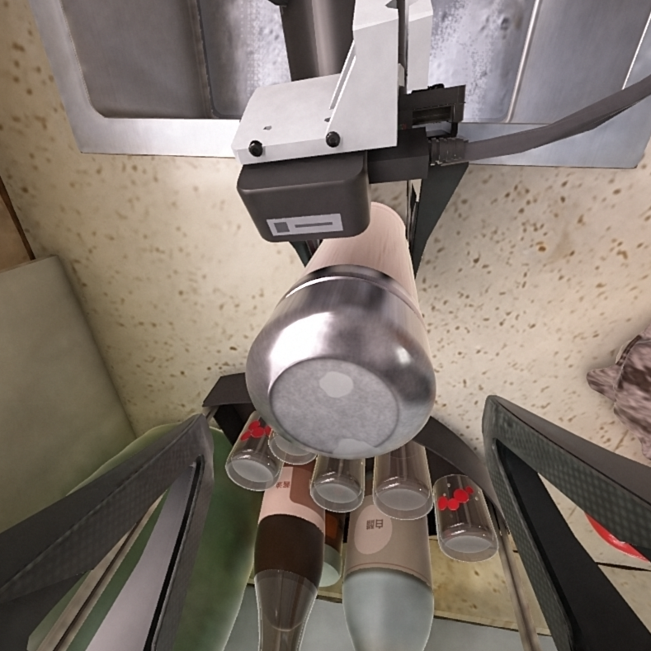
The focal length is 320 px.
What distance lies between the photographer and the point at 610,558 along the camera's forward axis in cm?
41.4

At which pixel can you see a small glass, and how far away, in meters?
[459, 517], 0.320 meters

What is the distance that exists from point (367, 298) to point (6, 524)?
41.1cm

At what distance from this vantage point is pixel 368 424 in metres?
0.098

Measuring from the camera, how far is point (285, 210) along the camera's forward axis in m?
0.104

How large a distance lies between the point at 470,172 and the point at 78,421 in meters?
0.448

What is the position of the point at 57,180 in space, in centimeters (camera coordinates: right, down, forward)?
(-22.8, -12.4, 27.6)

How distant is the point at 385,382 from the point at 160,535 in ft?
0.229

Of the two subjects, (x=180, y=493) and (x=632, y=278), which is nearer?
(x=180, y=493)

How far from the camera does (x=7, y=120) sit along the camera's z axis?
25.7cm

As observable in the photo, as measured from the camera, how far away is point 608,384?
0.276 metres

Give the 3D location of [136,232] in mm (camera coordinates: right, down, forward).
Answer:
(-168, -84, 288)

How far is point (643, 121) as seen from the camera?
0.192 meters

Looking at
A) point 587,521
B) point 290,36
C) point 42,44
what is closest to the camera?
point 290,36

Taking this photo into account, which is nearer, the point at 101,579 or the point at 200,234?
the point at 101,579

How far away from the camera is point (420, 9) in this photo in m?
0.069

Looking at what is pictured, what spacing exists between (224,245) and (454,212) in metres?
0.191

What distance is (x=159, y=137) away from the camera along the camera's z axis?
0.243 meters
